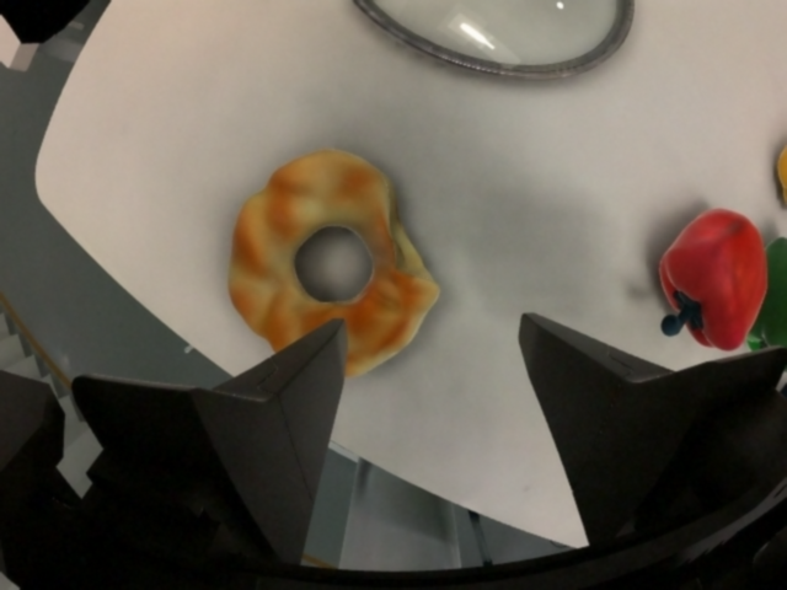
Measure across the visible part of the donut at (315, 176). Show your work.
Real size: about 9.6 cm
Edge pixels: (257, 191), (408, 342)
Apparent size = sqrt((408 - 257)^2 + (342 - 191)^2) = 214 px
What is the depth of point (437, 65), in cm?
14.3
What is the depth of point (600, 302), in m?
0.17
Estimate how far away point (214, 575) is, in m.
0.03
